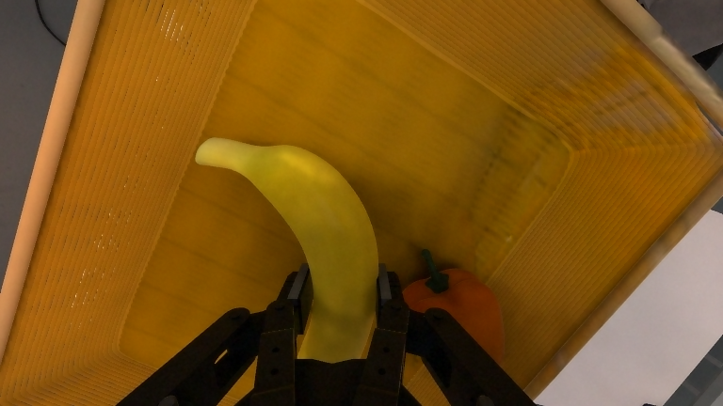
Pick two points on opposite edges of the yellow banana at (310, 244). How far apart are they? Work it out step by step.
Real span ≈ 12.2 cm
Endpoints: (260, 146), (364, 347)
Span in the image = sqrt((364 - 260)^2 + (347 - 146)^2) = 226 px
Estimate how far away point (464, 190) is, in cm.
21.1
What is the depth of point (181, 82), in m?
0.169
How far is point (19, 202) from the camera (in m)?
1.305
